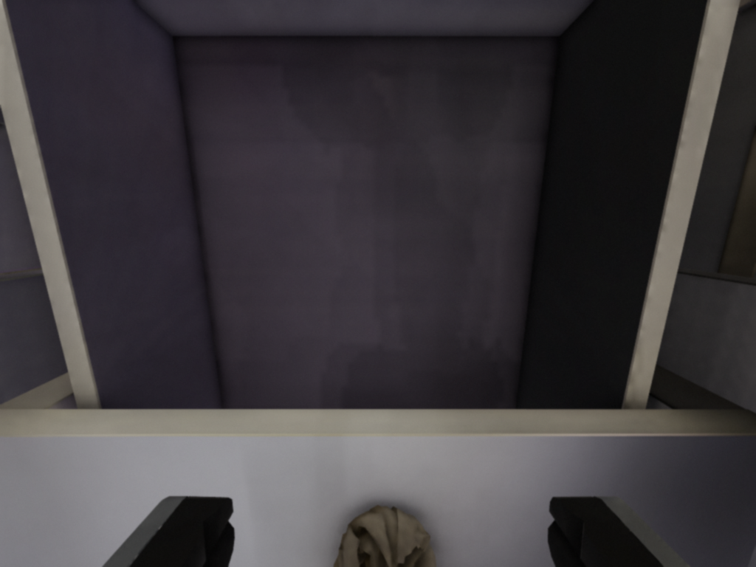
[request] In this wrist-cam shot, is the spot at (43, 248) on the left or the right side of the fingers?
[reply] Left, that's it.
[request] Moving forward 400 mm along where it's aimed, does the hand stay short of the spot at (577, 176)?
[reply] no
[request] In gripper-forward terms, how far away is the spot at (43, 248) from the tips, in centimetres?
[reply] Approx. 10.7 cm.
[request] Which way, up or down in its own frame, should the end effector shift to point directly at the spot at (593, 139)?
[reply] It's up.
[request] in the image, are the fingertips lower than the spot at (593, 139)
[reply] Yes.
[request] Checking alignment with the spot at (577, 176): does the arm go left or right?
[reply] Should be right.
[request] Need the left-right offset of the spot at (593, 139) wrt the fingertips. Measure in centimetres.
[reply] That's 16.6 cm right.
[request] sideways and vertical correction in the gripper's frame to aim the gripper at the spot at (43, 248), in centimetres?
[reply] Move 20.7 cm left and 7.0 cm up.
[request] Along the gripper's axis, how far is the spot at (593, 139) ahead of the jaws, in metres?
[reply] Roughly 0.163 m.
